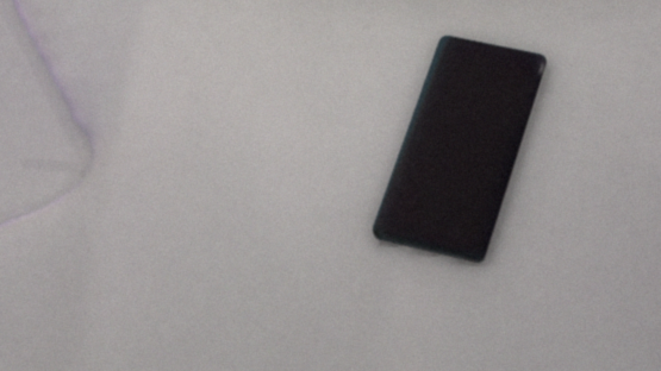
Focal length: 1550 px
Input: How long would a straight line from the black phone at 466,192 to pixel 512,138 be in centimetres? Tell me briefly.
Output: About 4.8 cm apart.
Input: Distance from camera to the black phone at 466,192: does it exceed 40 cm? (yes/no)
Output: Yes.
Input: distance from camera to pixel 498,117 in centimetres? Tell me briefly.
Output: I'd estimate 97.5 cm.
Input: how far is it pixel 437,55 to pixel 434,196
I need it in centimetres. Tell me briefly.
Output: It comes to 10.6 cm.
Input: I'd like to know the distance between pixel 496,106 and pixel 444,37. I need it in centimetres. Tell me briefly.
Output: It's about 6.4 cm.
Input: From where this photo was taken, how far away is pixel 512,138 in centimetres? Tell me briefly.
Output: Maybe 96.6 cm.
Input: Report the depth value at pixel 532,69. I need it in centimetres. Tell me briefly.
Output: Somewhere near 99.0 cm.
